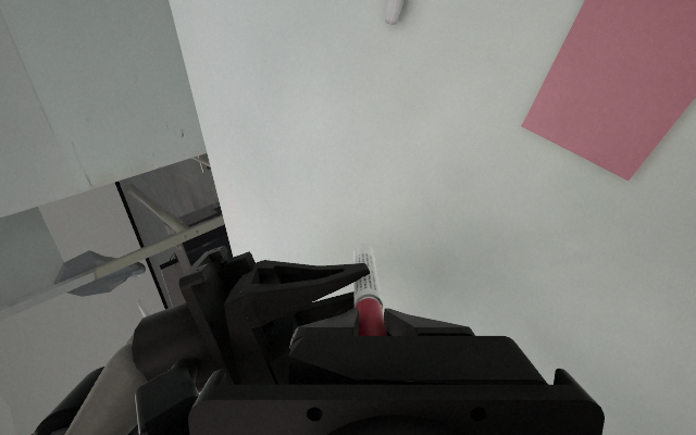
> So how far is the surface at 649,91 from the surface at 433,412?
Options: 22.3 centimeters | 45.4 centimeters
22.3 centimeters
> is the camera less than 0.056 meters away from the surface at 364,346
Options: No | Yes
No
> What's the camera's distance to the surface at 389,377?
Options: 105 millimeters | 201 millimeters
105 millimeters
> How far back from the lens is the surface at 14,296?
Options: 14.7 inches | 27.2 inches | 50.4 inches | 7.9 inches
50.4 inches
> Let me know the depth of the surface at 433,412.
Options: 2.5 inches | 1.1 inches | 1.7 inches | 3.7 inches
3.7 inches
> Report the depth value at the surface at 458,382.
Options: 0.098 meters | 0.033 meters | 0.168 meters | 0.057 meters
0.098 meters
